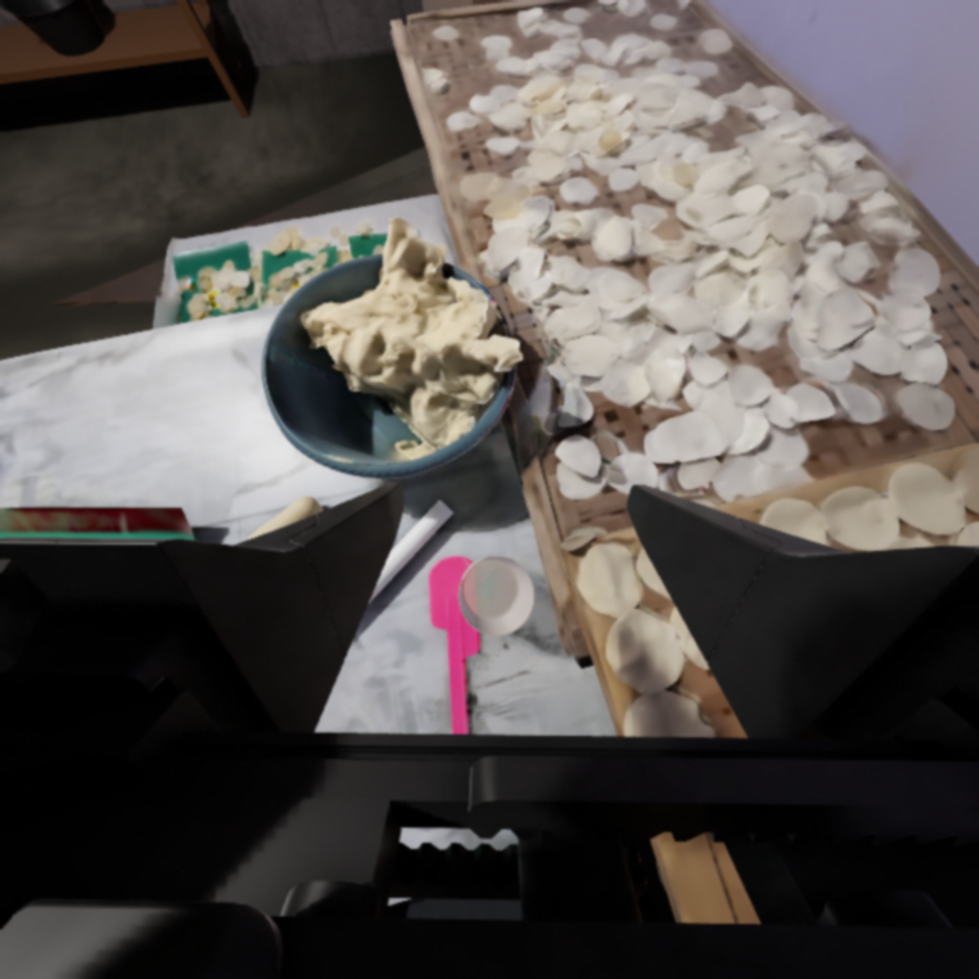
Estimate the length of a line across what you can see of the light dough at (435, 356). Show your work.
Actual size ≈ 15.3 cm
Opposite edges: (365, 292), (486, 403)
Apparent size = √((486 - 365)² + (403 - 292)²) = 164 px
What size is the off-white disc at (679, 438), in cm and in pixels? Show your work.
Actual size ≈ 7.2 cm
Opposite edges: (644, 445), (717, 431)
Apparent size = √((717 - 644)² + (445 - 431)²) = 74 px
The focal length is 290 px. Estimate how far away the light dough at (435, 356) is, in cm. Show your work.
Depth = focal length · actual size / apparent size = 290 · 15.3 / 164 = 27.1 cm
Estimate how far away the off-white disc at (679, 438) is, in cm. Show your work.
Depth = focal length · actual size / apparent size = 290 · 7.2 / 74 = 28.2 cm
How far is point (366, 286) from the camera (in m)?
0.30
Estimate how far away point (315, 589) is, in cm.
6.4
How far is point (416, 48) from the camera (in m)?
0.50
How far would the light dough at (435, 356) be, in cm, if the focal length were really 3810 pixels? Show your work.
Depth = focal length · actual size / apparent size = 3810 · 15.3 / 164 = 355.4 cm
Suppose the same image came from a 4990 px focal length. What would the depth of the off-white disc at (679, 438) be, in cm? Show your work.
Depth = focal length · actual size / apparent size = 4990 · 7.2 / 74 = 485.5 cm
